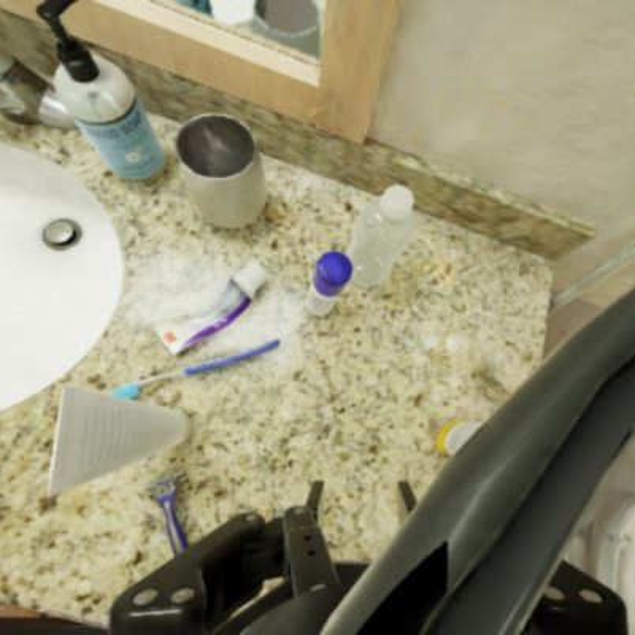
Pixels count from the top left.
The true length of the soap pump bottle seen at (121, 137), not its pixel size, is 121 mm.
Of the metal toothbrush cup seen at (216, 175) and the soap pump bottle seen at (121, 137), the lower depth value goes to the soap pump bottle.
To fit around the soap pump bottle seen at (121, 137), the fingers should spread 68 mm.
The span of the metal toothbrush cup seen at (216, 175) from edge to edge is 80 mm.
